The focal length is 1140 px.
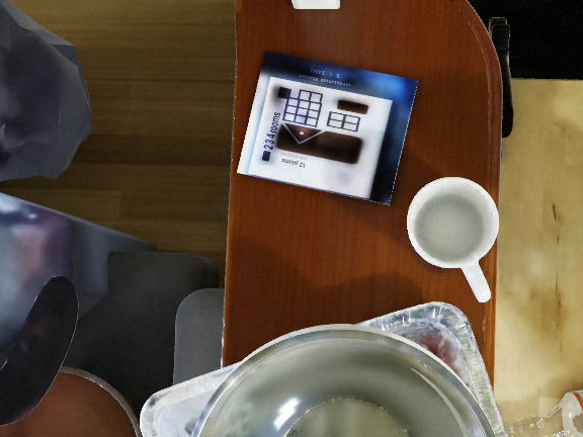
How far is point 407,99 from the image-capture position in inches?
45.70

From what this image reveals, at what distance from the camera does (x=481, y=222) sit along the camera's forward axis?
1.13m

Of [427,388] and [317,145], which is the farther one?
[317,145]

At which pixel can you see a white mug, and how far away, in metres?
[450, 233], 1.141 metres

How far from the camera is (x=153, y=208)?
89.94 inches

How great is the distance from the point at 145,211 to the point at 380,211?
1191mm

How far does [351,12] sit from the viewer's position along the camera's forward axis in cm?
117.8

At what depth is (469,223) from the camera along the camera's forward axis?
114.0 cm

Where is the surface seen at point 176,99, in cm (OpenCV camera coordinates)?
(-23.1, -23.9, 229.9)

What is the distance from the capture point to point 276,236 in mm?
1166

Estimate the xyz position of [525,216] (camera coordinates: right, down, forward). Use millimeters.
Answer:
(264, -2, 1300)

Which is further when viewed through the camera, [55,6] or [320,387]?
[55,6]

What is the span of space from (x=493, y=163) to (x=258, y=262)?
0.840 ft

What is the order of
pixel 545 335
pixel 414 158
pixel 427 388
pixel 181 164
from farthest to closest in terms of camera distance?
1. pixel 181 164
2. pixel 545 335
3. pixel 414 158
4. pixel 427 388

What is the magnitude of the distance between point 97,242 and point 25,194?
605 millimetres

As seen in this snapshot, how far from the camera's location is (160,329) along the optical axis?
179.9 cm

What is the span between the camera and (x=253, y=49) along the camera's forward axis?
118.5cm

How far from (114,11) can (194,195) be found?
16.38 inches
